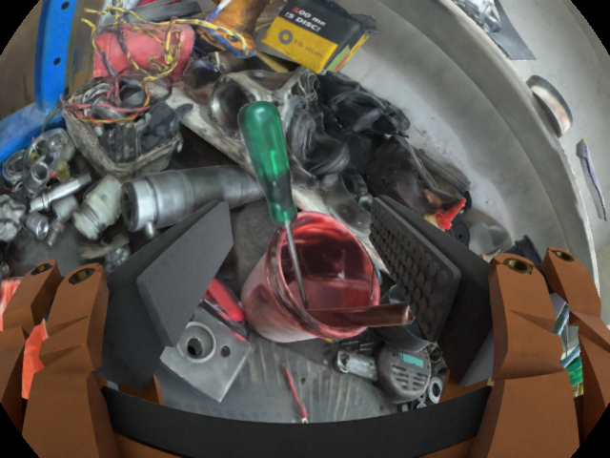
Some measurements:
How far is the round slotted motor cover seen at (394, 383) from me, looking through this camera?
0.239 metres.

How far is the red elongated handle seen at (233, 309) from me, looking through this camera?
0.218 metres.

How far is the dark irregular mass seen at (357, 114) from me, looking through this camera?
0.304 metres.

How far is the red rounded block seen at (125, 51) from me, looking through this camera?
0.183 metres.

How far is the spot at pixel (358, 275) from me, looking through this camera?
0.238 metres.

